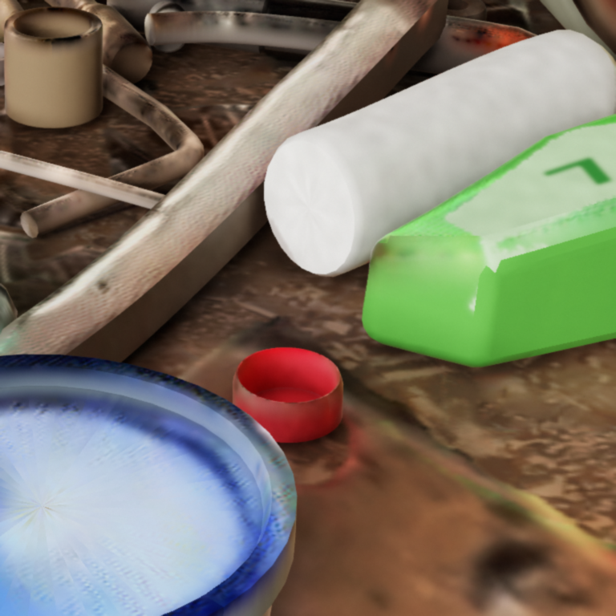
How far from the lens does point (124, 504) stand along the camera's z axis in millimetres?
517

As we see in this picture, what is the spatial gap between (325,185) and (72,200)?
0.344 ft

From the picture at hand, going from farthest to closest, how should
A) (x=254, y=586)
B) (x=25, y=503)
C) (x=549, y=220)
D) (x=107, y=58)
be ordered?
(x=107, y=58), (x=549, y=220), (x=25, y=503), (x=254, y=586)

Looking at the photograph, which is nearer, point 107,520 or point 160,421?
point 107,520

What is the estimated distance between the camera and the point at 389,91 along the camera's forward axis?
0.855m

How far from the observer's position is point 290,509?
1.672ft

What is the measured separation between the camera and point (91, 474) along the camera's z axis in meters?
0.528

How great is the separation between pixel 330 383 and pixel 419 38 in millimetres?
241

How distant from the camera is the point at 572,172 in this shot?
71.2 centimetres

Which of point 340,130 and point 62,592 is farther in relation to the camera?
point 340,130

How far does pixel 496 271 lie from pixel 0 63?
11.31 inches

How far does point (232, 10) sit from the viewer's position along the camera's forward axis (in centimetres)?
90.1

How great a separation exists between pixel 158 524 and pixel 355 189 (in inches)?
9.07

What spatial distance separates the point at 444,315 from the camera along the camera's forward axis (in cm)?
68.7

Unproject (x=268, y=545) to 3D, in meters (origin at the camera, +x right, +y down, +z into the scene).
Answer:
(-0.009, 0.056, 0.497)

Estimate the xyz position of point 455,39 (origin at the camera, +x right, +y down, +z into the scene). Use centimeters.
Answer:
(6.2, -11.3, 89.4)

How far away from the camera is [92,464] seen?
1.745 feet
